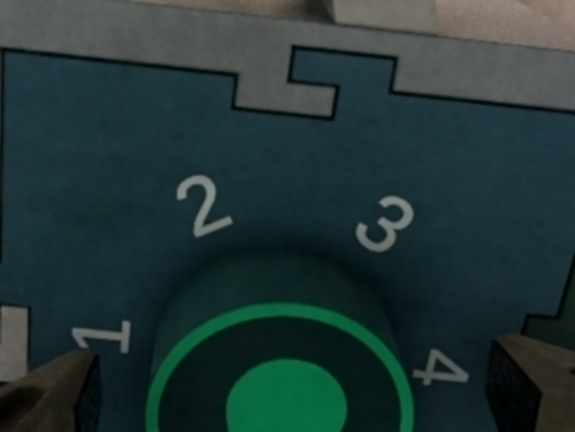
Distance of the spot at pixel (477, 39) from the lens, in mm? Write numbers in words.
one hundred forty-five millimetres
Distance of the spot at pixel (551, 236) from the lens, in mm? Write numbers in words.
one hundred fifty-eight millimetres
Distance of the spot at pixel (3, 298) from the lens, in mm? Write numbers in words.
one hundred fifty-six millimetres
